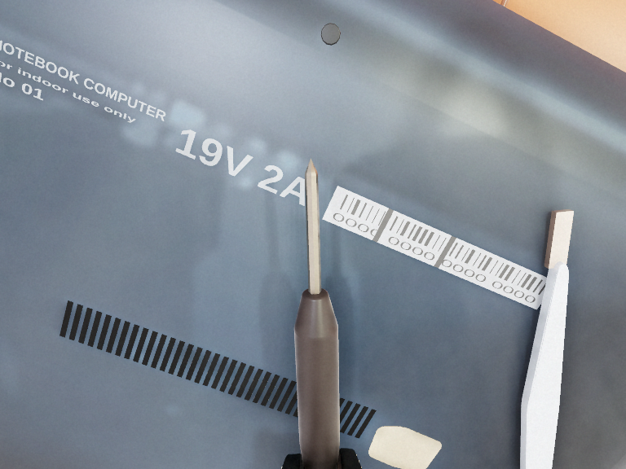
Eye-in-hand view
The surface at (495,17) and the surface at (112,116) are 9.0 centimeters apart.
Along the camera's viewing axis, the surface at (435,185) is 8.0 centimeters out.
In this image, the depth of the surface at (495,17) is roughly 7.5 centimeters.
